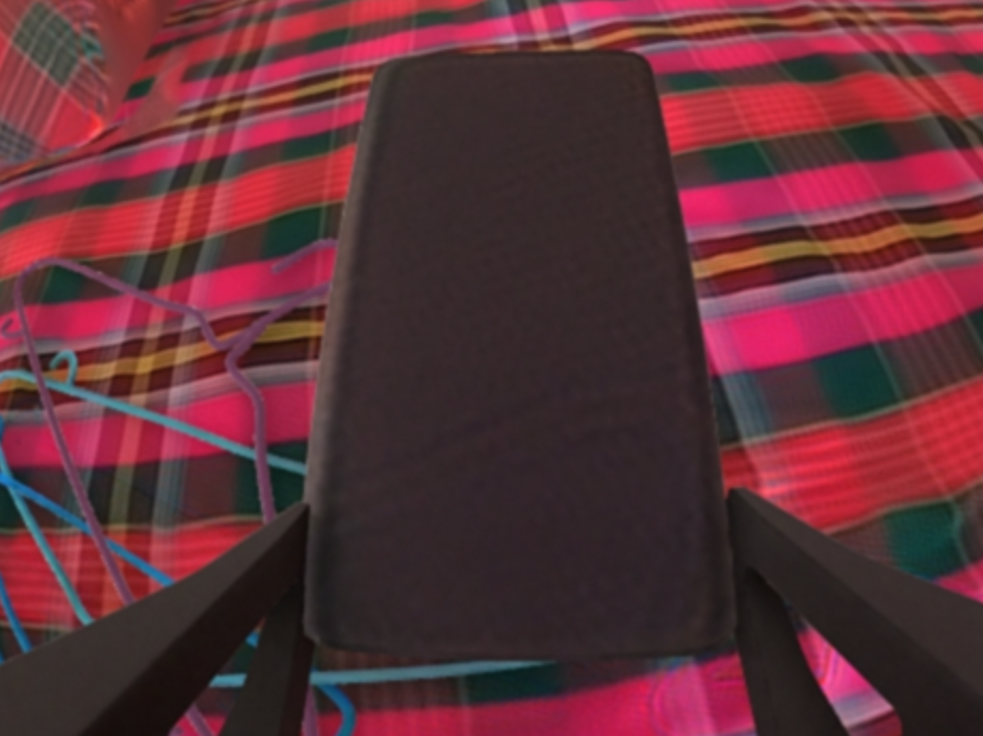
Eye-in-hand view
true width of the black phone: 7.4 cm
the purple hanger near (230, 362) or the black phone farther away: the purple hanger
